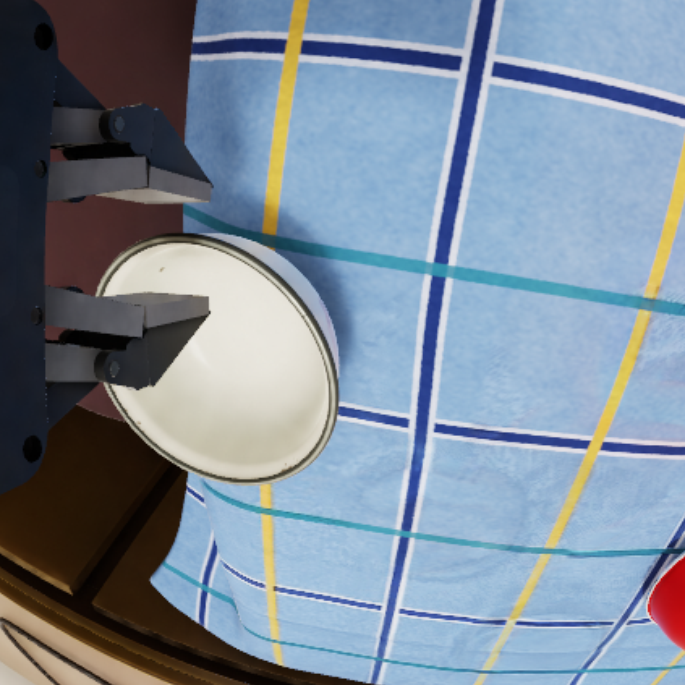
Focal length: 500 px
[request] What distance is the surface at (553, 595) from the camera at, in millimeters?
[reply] 272 millimeters
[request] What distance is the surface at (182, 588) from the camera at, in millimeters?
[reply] 391 millimeters
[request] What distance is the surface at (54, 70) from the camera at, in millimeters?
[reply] 67 millimeters
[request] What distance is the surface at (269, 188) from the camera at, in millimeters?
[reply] 193 millimeters
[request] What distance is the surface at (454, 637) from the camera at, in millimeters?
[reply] 308 millimeters
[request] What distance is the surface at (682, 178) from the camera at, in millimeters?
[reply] 152 millimeters
